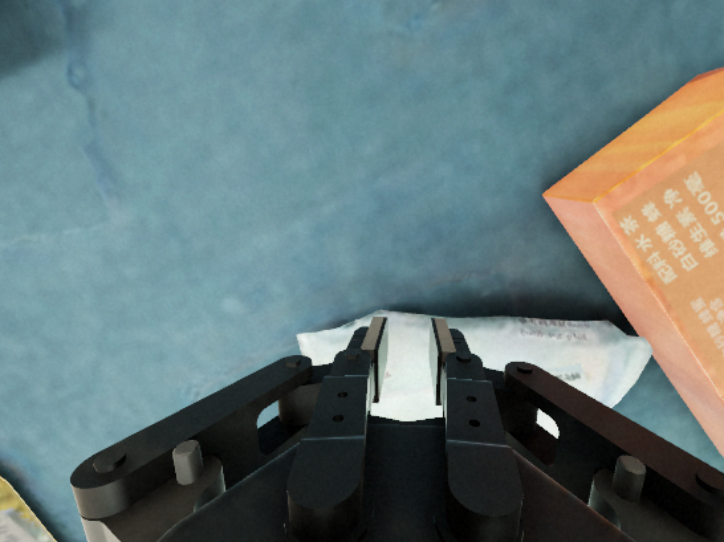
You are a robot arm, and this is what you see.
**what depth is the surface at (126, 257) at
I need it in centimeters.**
22.0

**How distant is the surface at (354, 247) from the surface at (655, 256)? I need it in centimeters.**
14.3

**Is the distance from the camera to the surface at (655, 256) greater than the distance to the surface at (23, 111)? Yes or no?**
No

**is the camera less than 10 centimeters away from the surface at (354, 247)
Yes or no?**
No

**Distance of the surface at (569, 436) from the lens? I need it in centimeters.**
7.7

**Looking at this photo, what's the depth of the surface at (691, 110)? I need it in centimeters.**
12.2

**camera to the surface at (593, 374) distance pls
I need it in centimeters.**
16.5

